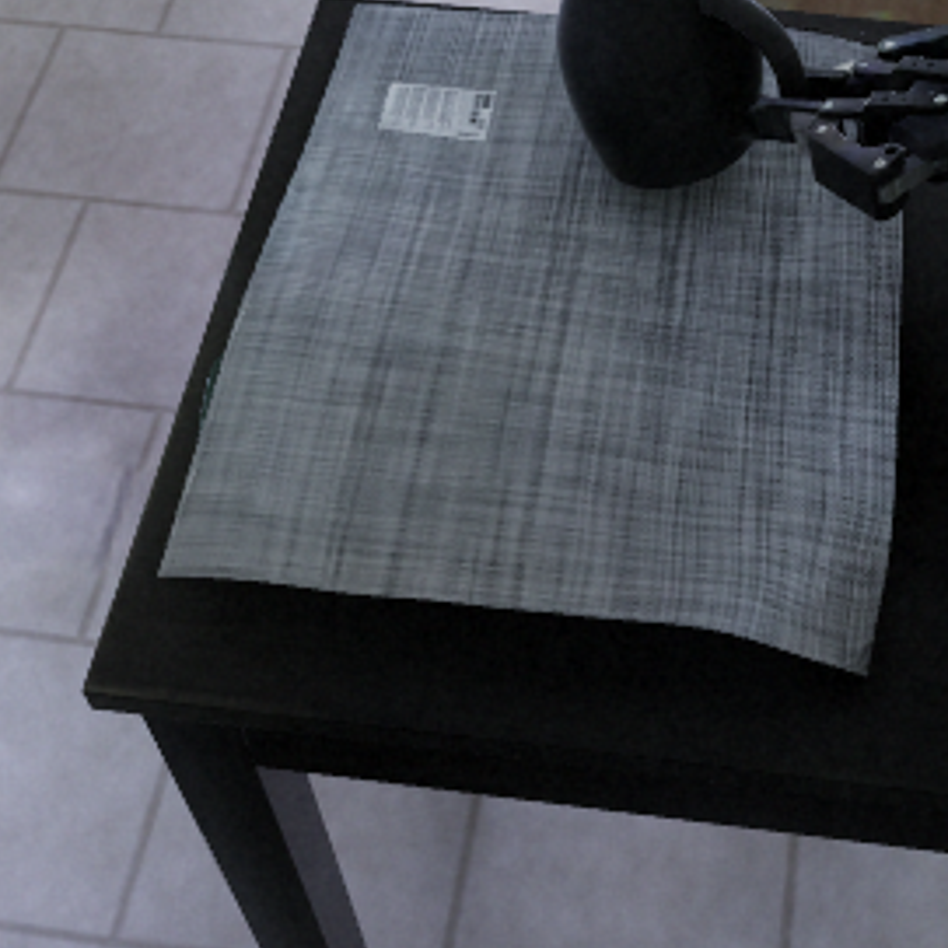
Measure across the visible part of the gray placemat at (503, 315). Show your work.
True span ≈ 33.4 cm
Edge pixels: (249, 280), (898, 371)
Span in the image = √((898 − 249)² + (371 − 280)²) = 655 px
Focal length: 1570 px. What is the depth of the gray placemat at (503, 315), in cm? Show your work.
Depth = focal length × true span / span in the image = 1570 × 33.4 / 655 = 80.1 cm
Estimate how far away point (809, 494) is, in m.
0.739
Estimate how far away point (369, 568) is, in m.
0.712
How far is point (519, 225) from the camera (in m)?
0.847
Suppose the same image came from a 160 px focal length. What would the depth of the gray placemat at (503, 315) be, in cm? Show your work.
Depth = focal length × true span / span in the image = 160 × 33.4 / 655 = 8.2 cm
